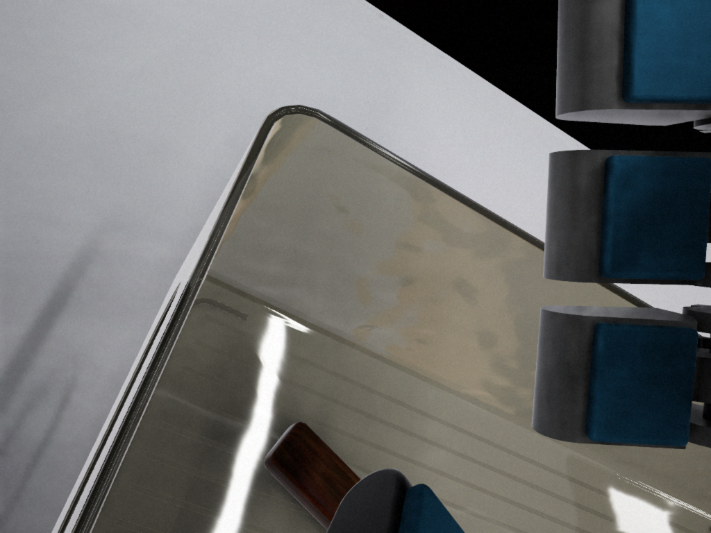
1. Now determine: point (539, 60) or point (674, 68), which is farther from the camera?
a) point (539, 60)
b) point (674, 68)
a) point (539, 60)
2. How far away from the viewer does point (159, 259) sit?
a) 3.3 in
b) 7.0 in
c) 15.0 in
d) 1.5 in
b) 7.0 in
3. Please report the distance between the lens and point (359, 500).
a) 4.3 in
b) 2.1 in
a) 4.3 in
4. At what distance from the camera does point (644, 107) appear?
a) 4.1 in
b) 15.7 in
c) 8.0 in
a) 4.1 in
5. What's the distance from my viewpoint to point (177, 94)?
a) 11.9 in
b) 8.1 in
b) 8.1 in
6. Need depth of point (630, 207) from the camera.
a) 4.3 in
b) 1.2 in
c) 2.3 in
a) 4.3 in
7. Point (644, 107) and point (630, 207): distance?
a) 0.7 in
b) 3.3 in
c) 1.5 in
a) 0.7 in
